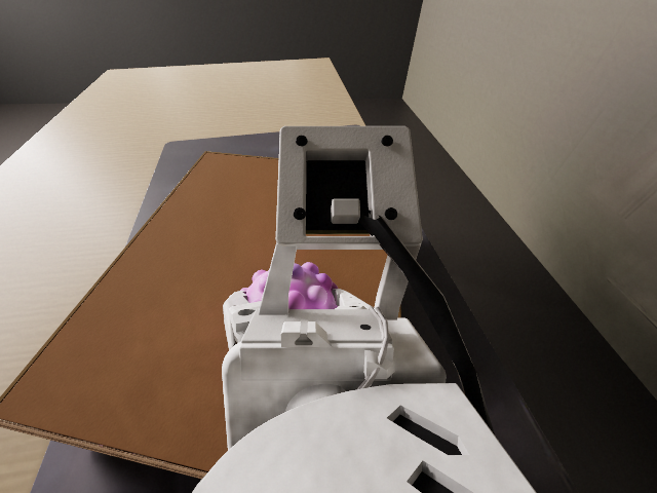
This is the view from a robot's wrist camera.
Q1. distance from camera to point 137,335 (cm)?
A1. 18.5 centimetres

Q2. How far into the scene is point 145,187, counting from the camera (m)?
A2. 0.440 metres

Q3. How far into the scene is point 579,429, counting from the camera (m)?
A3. 0.893 metres

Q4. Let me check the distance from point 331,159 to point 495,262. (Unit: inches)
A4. 56.5 inches

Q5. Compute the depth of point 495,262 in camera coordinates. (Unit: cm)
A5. 131.9 centimetres

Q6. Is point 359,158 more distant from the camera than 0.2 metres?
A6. No

